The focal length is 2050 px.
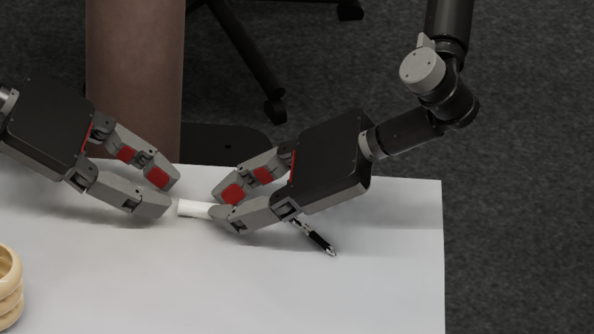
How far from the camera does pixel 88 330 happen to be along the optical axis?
287.0 cm

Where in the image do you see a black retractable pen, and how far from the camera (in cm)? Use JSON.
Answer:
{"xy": [325, 246], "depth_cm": 300.3}

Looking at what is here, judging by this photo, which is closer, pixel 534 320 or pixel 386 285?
pixel 386 285

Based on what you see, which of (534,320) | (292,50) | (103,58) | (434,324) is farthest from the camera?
(292,50)

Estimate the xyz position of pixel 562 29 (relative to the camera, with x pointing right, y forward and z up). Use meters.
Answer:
(0.570, 4.391, 0.297)

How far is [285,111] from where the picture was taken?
4.096 m

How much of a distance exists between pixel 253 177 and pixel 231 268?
0.492 ft

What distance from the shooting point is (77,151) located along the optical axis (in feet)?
9.660

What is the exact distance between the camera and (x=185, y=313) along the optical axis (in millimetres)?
2905

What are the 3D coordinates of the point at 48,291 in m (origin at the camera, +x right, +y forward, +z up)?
(-0.353, 2.918, -0.177)

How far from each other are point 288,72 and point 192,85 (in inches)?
8.10

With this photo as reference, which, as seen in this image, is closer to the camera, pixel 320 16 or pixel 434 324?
pixel 434 324

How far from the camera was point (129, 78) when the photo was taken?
322.8 centimetres

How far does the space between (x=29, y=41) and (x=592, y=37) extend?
1.195 meters

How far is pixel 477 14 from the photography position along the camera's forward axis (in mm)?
4408

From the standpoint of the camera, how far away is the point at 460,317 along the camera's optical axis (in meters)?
3.766

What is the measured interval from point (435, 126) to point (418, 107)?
0.127 ft

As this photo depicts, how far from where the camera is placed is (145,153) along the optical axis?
9.922 feet
